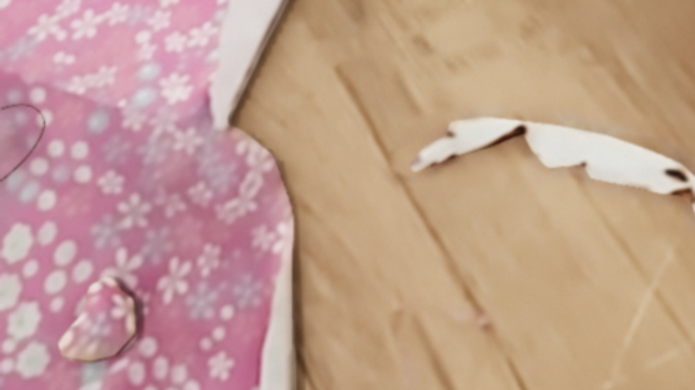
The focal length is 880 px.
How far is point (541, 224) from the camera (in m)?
0.27
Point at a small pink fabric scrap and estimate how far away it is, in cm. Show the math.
Position in the image: (96, 323)
Edges: (82, 362), (123, 292)
Span in pixels = √((123 - 82)² + (362 - 292)²) = 81 px
True span ≈ 2.2 cm
Distance from the camera = focal length · true span / span in pixels = 880 · 2.2 / 81 = 23.9 cm
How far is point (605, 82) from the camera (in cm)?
29.1
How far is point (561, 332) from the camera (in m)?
0.25
